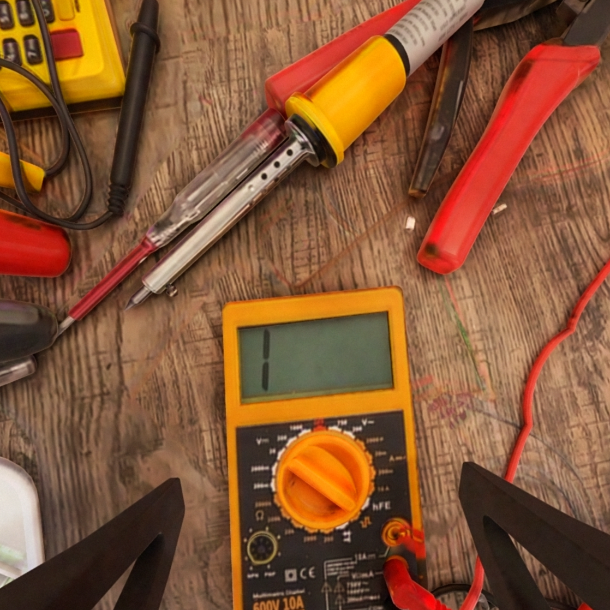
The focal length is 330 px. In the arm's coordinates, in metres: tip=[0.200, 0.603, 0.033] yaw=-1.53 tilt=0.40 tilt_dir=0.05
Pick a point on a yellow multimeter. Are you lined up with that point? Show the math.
Yellow multimeter: pixel (323, 474)
Spot straight below the gripper: (320, 464)
Error right in the image ≈ 0.001 m
Error up in the image ≈ -0.003 m
Image right, in the arm's axes = (cos(yaw), sin(yaw)) = (cos(-1.53), sin(-1.53)) = (0.041, -0.999)
Image up, in the arm's axes = (-sin(yaw), cos(yaw)) = (0.999, 0.041)
Move = error right * image right + error up * image up = 0.001 * (0.041, -0.999) + (-0.003) * (0.999, 0.041) = (-0.003, -0.001) m
Target = tip + move = (0.200, 0.603) + (-0.003, -0.001) = (0.197, 0.602) m
Length of the move = sqrt((-0.003)^2 + (-0.001)^2) = 0.003 m
Lined up (within 0.02 m)? 0.003 < 0.02, so yes
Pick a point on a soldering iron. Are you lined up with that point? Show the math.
Soldering iron: pixel (368, 73)
Spot straight below the gripper: (320, 464)
Error right in the image ≈ 0.021 m
Error up in the image ≈ 0.146 m
Image right, in the arm's axes = (cos(yaw), sin(yaw)) = (cos(-1.53), sin(-1.53)) = (0.041, -0.999)
Image up, in the arm's axes = (-sin(yaw), cos(yaw)) = (0.999, 0.041)
Move = error right * image right + error up * image up = 0.021 * (0.041, -0.999) + 0.146 * (0.999, 0.041) = (0.147, -0.015) m
Target = tip + move = (0.200, 0.603) + (0.147, -0.015) = (0.347, 0.588) m
Length of the move = sqrt(0.147^2 + (-0.015)^2) = 0.148 m
Lined up (within 0.02 m)? 0.148 >= 0.02, so no
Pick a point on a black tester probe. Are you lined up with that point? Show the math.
Black tester probe: pixel (127, 141)
Spot straight below the gripper: (320, 464)
Error right in the image ≈ -0.082 m
Error up in the image ≈ 0.137 m
Image right, in the arm's axes = (cos(yaw), sin(yaw)) = (cos(-1.53), sin(-1.53)) = (0.041, -0.999)
Image up, in the arm's axes = (-sin(yaw), cos(yaw)) = (0.999, 0.041)
Move = error right * image right + error up * image up = -0.082 * (0.041, -0.999) + 0.137 * (0.999, 0.041) = (0.134, 0.088) m
Target = tip + move = (0.200, 0.603) + (0.134, 0.088) = (0.334, 0.691) m
Length of the move = sqrt(0.134^2 + 0.088^2) = 0.160 m
Lined up (within 0.02 m)? 0.160 >= 0.02, so no
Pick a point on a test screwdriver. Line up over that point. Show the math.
Test screwdriver: pixel (253, 148)
Spot straight below the gripper: (320, 464)
Error right in the image ≈ -0.025 m
Error up in the image ≈ 0.129 m
Image right, in the arm's axes = (cos(yaw), sin(yaw)) = (cos(-1.53), sin(-1.53)) = (0.041, -0.999)
Image up, in the arm's axes = (-sin(yaw), cos(yaw)) = (0.999, 0.041)
Move = error right * image right + error up * image up = -0.025 * (0.041, -0.999) + 0.129 * (0.999, 0.041) = (0.128, 0.030) m
Target = tip + move = (0.200, 0.603) + (0.128, 0.030) = (0.328, 0.633) m
Length of the move = sqrt(0.128^2 + 0.030^2) = 0.131 m
Lined up before moving (within 0.02 m)? 0.131 >= 0.02, so no
